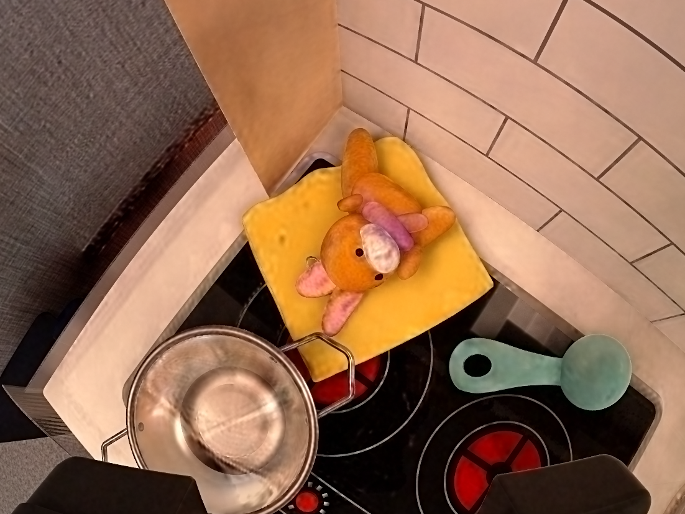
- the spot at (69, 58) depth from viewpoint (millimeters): 185
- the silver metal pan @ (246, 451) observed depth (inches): 8
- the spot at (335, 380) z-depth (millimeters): 209
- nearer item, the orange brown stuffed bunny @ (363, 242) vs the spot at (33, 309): orange brown stuffed bunny @ (363, 242)
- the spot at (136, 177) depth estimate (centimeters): 30
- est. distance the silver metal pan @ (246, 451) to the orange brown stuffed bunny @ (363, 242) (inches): 5
